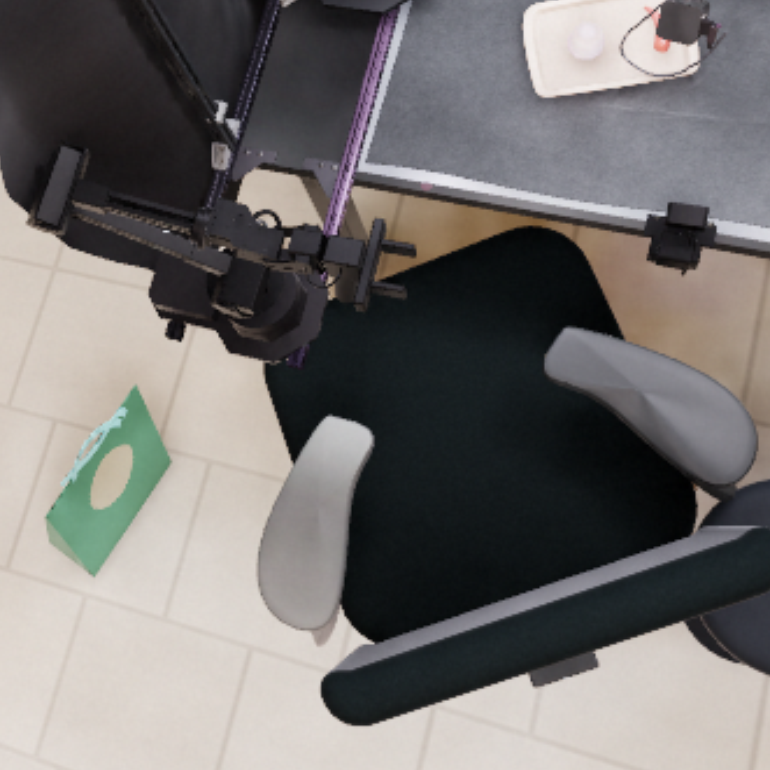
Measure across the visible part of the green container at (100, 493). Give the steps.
True size ≈ 30.7 cm
Opposite edges: (62, 551), (150, 418)
Size in the image = √((150 - 62)² + (551 - 418)²) = 159 px
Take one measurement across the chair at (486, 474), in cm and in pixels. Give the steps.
True size ≈ 63.2 cm
Opposite edges: (255, 564), (719, 384)
Size in the image = √((719 - 255)² + (564 - 384)²) = 498 px
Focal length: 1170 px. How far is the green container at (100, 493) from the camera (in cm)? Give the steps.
Distance = focal length · true size / size in the image = 1170 · 30.7 / 159 = 225.9 cm
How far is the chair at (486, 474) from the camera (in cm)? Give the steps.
Distance = focal length · true size / size in the image = 1170 · 63.2 / 498 = 148.5 cm
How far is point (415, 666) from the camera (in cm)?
124.2
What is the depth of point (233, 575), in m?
2.227
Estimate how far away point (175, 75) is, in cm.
142.4
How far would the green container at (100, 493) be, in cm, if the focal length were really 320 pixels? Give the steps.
Distance = focal length · true size / size in the image = 320 · 30.7 / 159 = 61.8 cm
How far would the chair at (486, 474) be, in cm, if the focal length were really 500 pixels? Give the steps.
Distance = focal length · true size / size in the image = 500 · 63.2 / 498 = 63.5 cm
